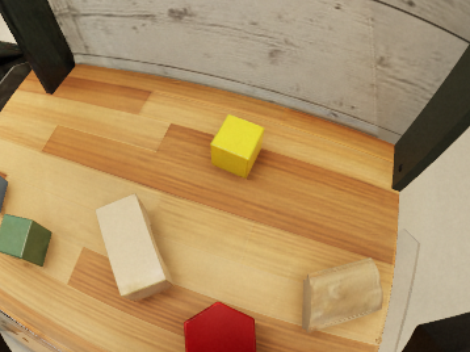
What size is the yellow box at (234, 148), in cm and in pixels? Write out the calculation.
True span ≈ 3.9 cm
Edges: (225, 170), (246, 121)
Span in the image = sqrt((246 - 225)^2 + (170 - 121)^2) = 53 px
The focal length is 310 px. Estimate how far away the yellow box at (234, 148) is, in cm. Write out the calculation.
Distance = focal length * true span / span in the image = 310 * 3.9 / 53 = 22.8 cm
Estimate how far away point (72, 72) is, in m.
0.28
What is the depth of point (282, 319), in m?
0.19
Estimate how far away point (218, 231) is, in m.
0.22
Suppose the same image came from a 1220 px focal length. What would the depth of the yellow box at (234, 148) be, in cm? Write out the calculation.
Distance = focal length * true span / span in the image = 1220 * 3.9 / 53 = 89.8 cm
